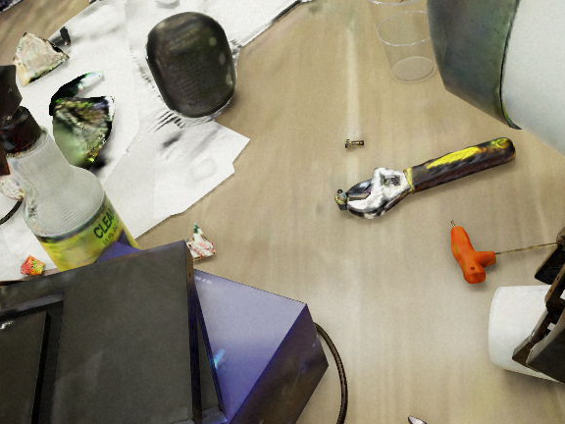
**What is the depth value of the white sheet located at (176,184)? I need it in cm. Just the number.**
79

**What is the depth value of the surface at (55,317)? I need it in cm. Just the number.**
53

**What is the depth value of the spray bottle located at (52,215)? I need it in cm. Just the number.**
58

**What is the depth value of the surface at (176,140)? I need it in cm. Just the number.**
84

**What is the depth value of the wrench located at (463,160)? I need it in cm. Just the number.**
69

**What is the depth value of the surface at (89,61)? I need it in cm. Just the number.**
102

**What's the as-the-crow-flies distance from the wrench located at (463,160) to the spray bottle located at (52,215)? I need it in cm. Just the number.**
37

